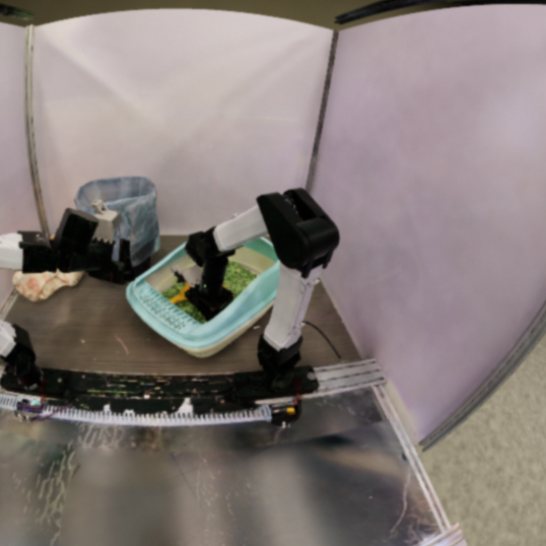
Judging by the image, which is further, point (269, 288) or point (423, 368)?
point (269, 288)

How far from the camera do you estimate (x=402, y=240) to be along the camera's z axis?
67.3cm

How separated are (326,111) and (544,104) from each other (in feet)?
2.859

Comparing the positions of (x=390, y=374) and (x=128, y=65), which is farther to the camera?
(x=128, y=65)

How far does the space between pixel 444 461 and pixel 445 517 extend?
1079mm

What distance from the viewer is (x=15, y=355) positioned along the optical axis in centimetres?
41.6

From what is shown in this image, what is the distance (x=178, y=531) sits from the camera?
0.356 meters

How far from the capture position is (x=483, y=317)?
0.440 m

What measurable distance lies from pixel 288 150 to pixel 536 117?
94.7 cm

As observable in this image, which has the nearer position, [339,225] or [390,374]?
[390,374]

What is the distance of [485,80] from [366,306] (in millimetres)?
672

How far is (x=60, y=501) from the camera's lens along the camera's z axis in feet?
1.064

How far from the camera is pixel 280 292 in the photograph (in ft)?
1.662

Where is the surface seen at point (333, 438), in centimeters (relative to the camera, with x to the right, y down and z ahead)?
(13.8, 37.2, 57.0)

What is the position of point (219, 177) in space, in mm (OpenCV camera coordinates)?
(-216, -390, 1123)

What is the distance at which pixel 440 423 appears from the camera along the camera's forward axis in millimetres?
509

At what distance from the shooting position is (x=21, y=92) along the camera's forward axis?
2.132 feet
